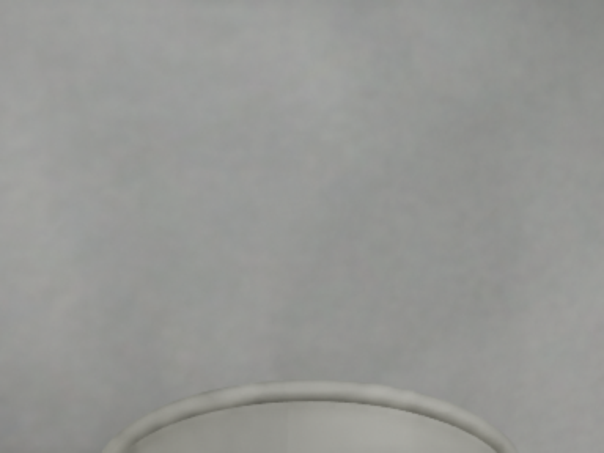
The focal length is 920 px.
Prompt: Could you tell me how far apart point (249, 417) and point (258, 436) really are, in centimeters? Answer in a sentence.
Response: The actual distance between point (249, 417) and point (258, 436) is close to 0.4 centimeters.

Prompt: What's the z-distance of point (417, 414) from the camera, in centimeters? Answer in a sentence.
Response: Measured from the camera, point (417, 414) is 14.4 centimeters away.

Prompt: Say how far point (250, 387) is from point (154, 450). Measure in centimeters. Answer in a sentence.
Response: Between point (250, 387) and point (154, 450), the distance is 2.0 centimeters.

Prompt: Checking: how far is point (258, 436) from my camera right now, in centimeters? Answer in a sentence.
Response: Point (258, 436) has a depth from the camera of 13.9 centimeters.

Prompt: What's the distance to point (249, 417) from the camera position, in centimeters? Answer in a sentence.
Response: Measured from the camera, point (249, 417) is 14.1 centimeters away.

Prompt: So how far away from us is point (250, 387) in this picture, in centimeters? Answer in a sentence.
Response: From where the picture was taken, point (250, 387) is about 14.1 centimeters away.

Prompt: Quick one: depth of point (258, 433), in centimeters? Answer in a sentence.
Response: From the viewpoint of this photo, point (258, 433) is 13.9 centimeters away.

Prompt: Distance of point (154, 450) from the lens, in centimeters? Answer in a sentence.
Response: The z-distance from the camera to point (154, 450) is 14.7 centimeters.

